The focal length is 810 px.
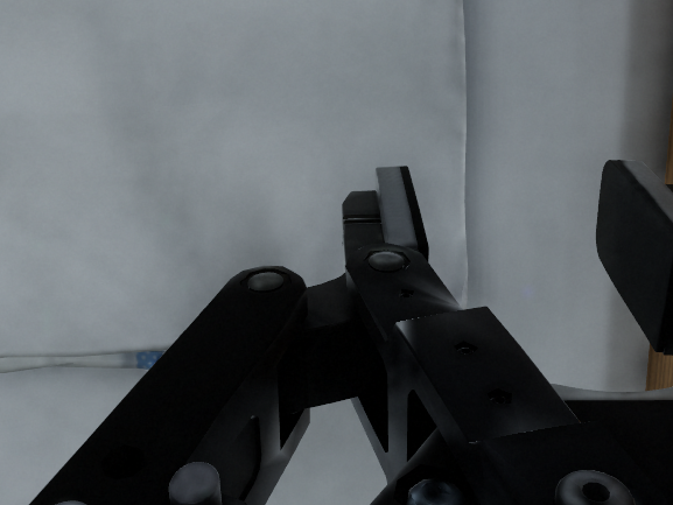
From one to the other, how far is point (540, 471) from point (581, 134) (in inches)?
6.71

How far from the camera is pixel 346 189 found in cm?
22.8

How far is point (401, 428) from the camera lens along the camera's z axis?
0.105 meters

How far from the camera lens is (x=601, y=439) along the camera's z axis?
78mm

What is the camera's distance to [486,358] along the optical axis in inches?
3.69

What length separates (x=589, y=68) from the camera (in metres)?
0.220

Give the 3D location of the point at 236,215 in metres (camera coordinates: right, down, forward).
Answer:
(-0.029, -0.011, 0.230)

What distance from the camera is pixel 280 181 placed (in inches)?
8.90

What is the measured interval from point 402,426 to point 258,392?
19 mm

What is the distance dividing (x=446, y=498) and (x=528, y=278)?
0.567 ft

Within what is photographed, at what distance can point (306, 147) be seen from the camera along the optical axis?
0.222m

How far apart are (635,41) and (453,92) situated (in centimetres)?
5.0

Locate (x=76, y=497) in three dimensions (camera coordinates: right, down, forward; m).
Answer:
(-0.026, 0.024, 0.082)

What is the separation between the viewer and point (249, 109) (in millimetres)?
216

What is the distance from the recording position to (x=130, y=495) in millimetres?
82

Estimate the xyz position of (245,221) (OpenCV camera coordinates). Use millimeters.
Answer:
(-26, -9, 231)
